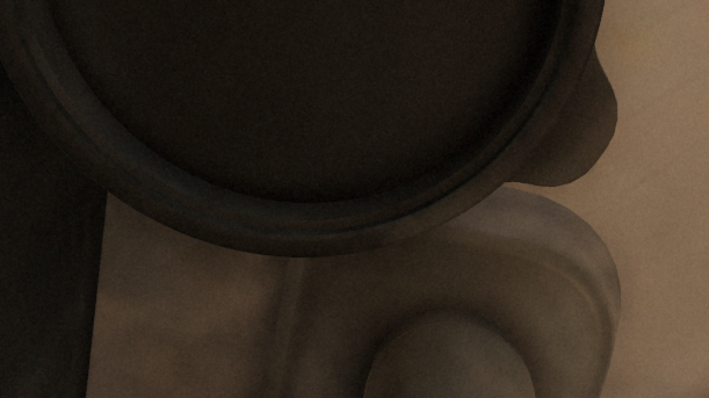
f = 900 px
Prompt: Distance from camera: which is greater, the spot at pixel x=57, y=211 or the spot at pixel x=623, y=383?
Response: the spot at pixel x=623, y=383

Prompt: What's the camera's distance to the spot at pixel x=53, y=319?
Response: 0.159 m

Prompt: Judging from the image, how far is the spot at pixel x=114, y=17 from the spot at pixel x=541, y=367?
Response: 0.093 m

